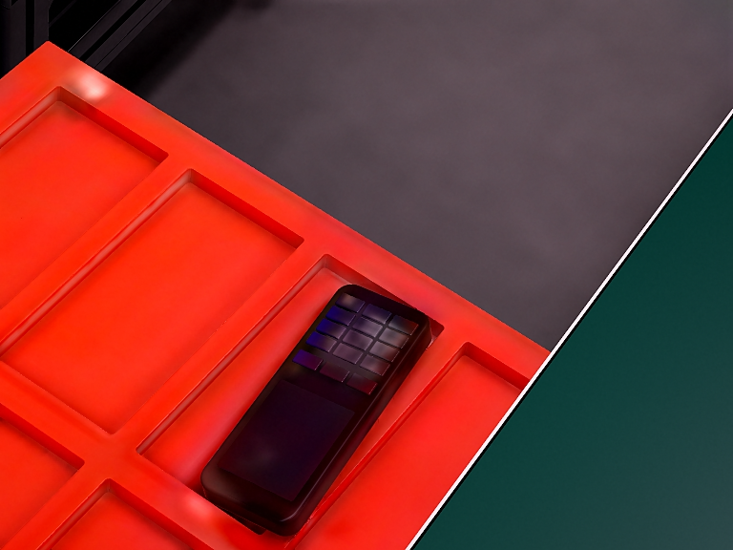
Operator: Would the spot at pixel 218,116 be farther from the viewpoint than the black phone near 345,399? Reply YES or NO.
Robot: YES
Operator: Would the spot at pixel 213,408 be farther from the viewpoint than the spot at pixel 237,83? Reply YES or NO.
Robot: NO
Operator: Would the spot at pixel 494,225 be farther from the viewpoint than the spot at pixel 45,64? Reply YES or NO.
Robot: YES
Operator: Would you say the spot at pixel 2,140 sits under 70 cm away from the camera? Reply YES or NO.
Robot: NO
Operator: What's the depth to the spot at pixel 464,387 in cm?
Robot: Roughly 99.8 cm
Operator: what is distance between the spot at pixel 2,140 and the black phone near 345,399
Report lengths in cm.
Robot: Roughly 22.3 cm
